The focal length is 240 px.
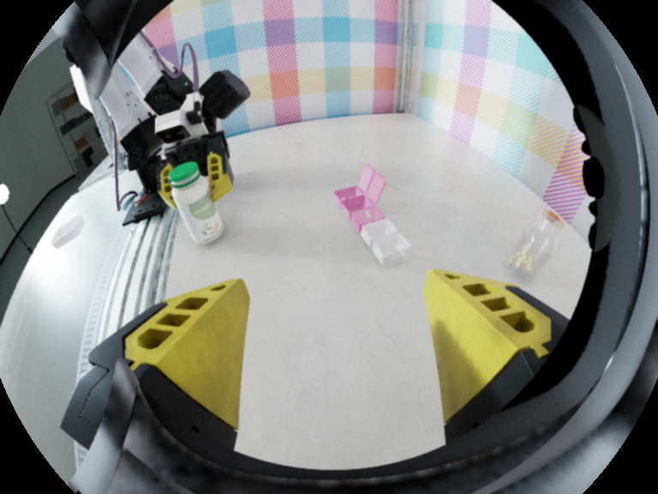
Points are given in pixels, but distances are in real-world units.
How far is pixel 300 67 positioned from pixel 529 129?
652mm

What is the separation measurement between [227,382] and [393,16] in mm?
964

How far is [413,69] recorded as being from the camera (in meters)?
0.650

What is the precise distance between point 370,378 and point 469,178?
1.389 ft

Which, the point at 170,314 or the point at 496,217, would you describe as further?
the point at 496,217

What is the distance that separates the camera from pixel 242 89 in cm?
31.3

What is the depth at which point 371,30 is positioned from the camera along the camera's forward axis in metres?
0.560

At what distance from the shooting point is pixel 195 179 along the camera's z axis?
25.3cm

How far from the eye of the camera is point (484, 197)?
0.378 meters

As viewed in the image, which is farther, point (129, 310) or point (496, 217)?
point (496, 217)

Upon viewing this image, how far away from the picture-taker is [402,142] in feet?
1.771

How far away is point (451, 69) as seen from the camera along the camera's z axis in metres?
0.502

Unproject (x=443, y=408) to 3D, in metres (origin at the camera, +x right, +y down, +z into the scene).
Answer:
(0.045, 0.063, 0.073)

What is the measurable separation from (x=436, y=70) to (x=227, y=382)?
84.3cm

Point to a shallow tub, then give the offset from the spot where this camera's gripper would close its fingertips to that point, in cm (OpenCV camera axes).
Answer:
[61, 240], offset (-64.7, -3.2, 22.7)

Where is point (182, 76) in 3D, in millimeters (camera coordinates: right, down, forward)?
(-251, -290, 291)

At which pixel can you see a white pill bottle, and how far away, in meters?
(206, 213), 0.283 meters

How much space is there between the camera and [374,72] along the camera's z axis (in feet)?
2.215

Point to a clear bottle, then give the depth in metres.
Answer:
[538,247], 0.207 metres

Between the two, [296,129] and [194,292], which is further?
[296,129]
